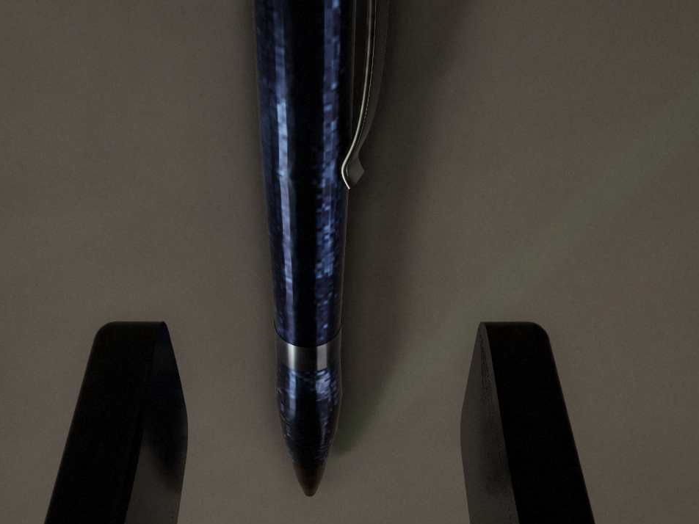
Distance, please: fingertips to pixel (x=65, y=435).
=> roughly 8.9 cm
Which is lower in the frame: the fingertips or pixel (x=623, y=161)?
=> the fingertips
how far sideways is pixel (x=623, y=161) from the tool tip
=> 4.2 cm right
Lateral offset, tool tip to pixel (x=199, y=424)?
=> 2.4 cm left
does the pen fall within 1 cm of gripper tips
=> no
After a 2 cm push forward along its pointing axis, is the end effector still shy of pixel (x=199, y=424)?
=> yes
